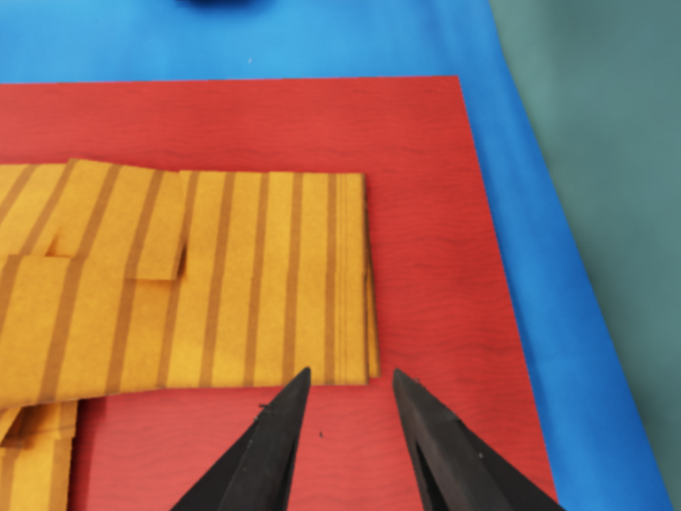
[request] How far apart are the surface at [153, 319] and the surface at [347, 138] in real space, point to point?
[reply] 0.194 m
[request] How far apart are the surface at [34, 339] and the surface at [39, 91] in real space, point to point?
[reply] 0.214 m
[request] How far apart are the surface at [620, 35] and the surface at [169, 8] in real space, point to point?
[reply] 0.506 m
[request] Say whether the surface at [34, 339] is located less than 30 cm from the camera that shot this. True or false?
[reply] true
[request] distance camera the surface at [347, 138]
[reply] 0.216 m
